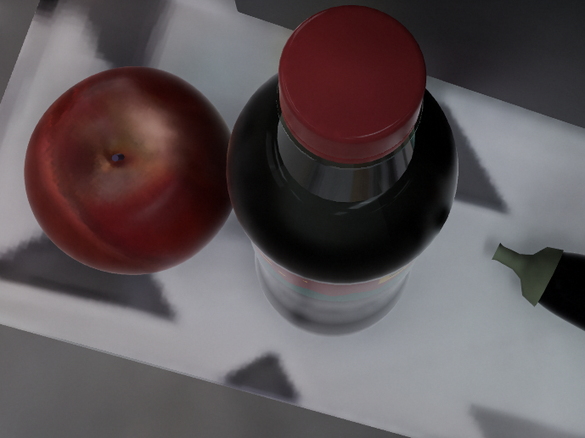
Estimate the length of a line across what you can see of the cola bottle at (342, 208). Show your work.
Actual size ≈ 5.8 cm
Edges: (230, 197), (446, 220)
Size in pixels = √((446 - 230)² + (220 - 197)²) = 217 px
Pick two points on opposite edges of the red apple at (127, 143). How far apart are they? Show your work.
Actual size ≈ 8.1 cm
Edges: (126, 66), (129, 274)
Size in pixels = √((129 - 126)² + (274 - 66)²) = 208 px
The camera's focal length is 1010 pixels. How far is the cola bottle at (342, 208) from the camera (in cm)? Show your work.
Depth = focal length × actual size / size in pixels = 1010 × 5.8 / 217 = 27.0 cm
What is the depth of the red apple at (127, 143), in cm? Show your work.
Depth = focal length × actual size / size in pixels = 1010 × 8.1 / 208 = 39.3 cm
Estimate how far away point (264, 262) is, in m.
0.316
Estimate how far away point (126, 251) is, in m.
0.380
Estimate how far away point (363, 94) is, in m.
0.206
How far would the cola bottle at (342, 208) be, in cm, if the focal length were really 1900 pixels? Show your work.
Depth = focal length × actual size / size in pixels = 1900 × 5.8 / 217 = 50.8 cm
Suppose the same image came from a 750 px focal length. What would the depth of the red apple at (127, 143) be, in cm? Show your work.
Depth = focal length × actual size / size in pixels = 750 × 8.1 / 208 = 29.2 cm
